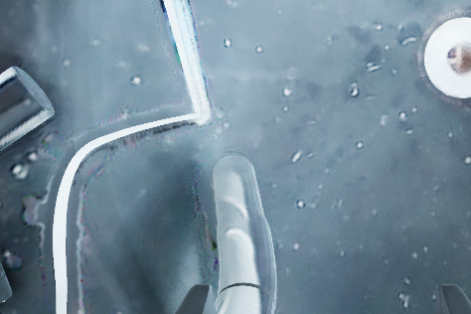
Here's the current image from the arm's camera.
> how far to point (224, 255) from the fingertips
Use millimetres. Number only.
188
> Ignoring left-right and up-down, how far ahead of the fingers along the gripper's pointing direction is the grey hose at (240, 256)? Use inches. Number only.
4.7
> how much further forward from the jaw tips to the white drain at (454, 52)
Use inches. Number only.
14.2
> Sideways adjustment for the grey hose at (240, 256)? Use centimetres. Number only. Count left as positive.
3.5
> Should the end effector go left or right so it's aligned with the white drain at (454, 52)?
right
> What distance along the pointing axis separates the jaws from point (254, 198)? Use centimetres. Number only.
16.2
